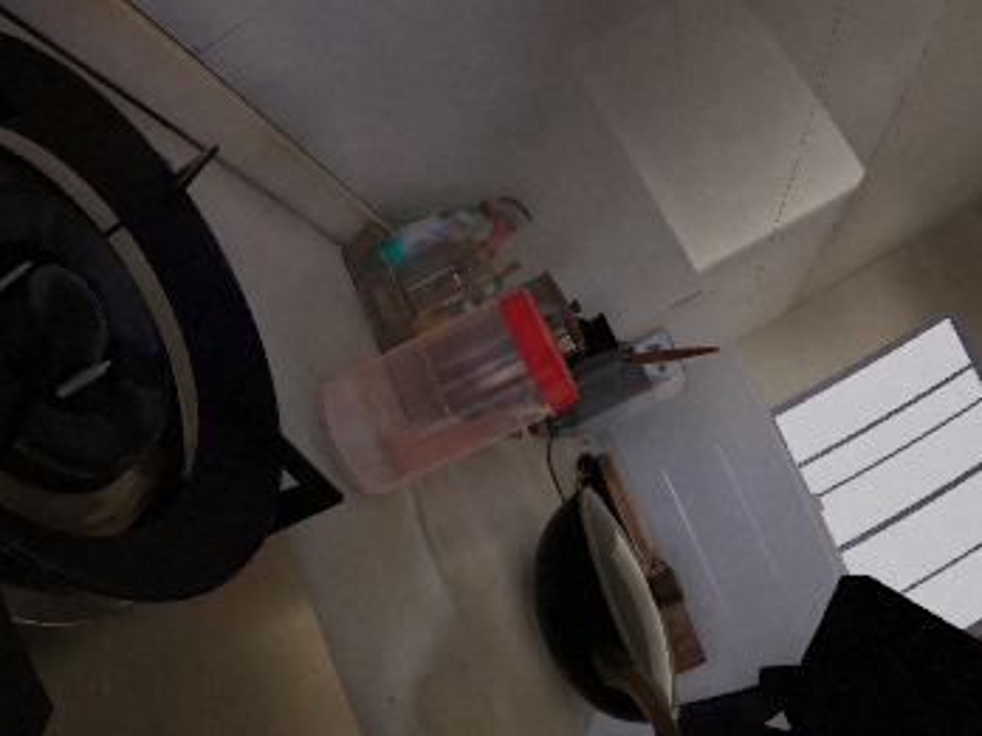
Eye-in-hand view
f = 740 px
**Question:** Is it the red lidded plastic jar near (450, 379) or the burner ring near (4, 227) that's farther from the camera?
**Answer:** red lidded plastic jar

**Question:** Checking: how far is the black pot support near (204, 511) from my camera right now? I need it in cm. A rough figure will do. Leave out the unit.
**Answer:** 29

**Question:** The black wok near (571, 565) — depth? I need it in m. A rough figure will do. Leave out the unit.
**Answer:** 0.77

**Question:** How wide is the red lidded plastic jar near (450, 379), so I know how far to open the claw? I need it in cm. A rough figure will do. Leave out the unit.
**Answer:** 9

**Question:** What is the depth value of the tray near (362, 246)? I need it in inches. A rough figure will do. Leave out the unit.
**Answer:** 32

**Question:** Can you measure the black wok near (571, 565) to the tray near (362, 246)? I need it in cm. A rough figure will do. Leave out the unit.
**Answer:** 42

